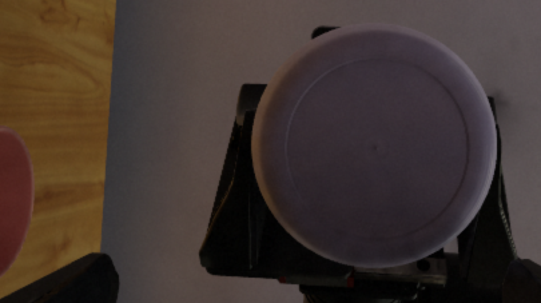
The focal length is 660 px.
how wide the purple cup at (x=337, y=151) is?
I'd say 5.5 cm.

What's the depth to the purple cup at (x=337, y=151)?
14.9 cm from the camera.

